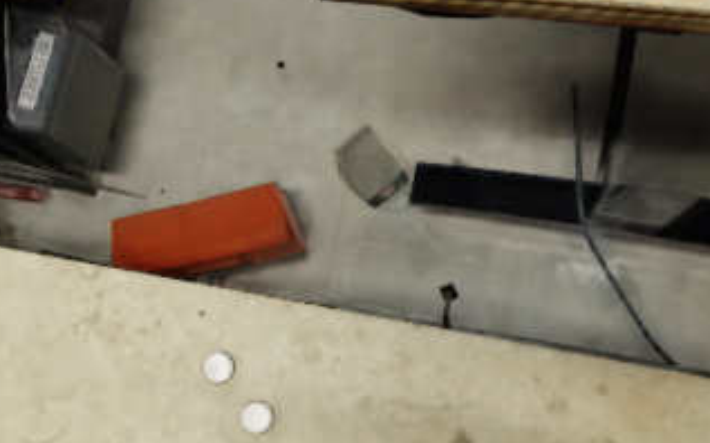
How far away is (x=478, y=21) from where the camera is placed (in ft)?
4.45

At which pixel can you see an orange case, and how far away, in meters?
[247, 218], 1.262 meters

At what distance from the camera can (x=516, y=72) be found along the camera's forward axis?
1329 millimetres

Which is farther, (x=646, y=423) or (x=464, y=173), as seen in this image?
(x=464, y=173)

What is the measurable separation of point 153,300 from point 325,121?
1.01 meters

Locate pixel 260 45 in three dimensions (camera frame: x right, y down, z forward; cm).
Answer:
(-16.9, -31.4, 141.0)

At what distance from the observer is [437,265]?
4.217ft

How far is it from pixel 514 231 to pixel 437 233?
12.4 cm

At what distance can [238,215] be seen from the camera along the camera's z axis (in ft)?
4.15

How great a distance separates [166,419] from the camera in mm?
357

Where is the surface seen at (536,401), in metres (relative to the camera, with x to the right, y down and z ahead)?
(0.078, 0.078, 0.333)

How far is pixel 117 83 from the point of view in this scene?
1400 millimetres

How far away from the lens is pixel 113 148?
4.644ft

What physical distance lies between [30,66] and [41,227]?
1.167 feet

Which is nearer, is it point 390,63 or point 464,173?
point 464,173

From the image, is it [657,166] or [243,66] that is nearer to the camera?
[657,166]

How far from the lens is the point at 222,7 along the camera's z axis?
1.44m

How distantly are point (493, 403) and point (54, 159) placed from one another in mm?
1069
